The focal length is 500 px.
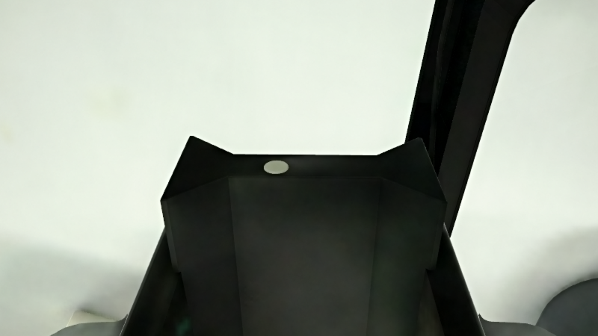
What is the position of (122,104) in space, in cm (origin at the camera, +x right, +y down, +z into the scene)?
(-5.8, -2.1, 16.7)

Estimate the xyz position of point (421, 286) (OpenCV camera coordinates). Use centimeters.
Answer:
(2.0, 2.0, 8.2)

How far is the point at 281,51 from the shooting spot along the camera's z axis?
0.155 m

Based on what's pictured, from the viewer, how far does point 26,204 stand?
0.190 m

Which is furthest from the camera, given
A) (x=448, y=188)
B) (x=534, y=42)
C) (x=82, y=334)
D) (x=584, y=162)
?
(x=448, y=188)

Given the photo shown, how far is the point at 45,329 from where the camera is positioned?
22.9 centimetres

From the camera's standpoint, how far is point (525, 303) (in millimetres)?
201

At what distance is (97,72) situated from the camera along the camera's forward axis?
6.34 inches

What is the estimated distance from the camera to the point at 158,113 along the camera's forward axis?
0.168 m

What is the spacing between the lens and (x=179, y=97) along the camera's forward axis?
0.541 feet

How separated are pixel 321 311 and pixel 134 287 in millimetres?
142

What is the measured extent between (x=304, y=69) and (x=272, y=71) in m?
0.010

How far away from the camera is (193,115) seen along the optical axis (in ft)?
0.552

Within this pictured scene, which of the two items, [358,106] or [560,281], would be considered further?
[560,281]

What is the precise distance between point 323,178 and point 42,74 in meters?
0.123

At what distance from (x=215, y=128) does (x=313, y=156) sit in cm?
9.2

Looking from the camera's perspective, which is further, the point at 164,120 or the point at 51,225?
the point at 51,225

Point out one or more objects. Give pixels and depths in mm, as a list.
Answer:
- black scoop (232, 230): 84 mm
